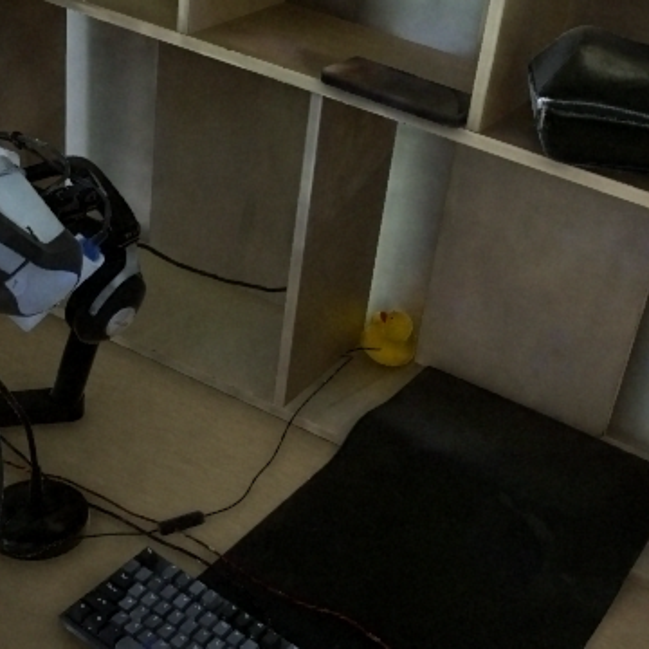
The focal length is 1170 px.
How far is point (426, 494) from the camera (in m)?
1.509
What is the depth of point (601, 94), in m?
1.193
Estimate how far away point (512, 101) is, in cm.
136.4
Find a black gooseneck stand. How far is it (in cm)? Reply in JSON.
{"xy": [58, 507], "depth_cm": 137.7}
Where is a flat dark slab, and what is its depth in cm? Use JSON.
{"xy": [365, 71], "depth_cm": 136.9}
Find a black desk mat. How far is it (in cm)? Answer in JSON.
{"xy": [485, 512], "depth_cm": 148.6}
